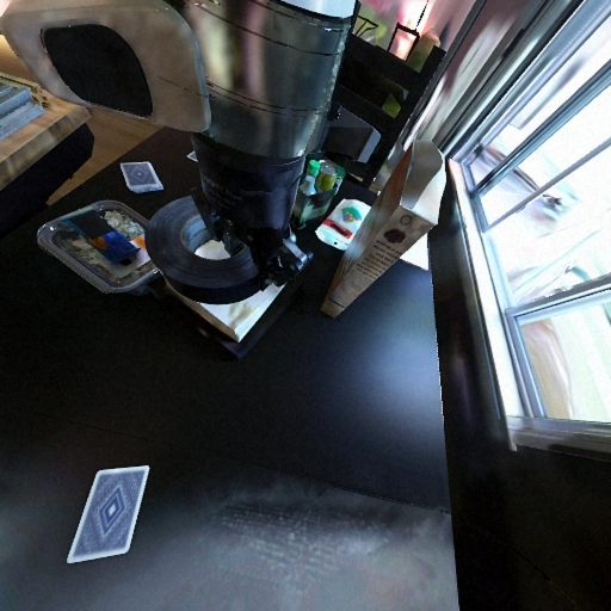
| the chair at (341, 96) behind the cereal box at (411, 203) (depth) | 62.1 cm |
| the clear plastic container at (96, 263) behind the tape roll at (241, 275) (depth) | 8.5 cm |
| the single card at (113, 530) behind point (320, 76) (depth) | 16.3 cm |
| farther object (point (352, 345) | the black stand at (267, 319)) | Point (352, 345) |
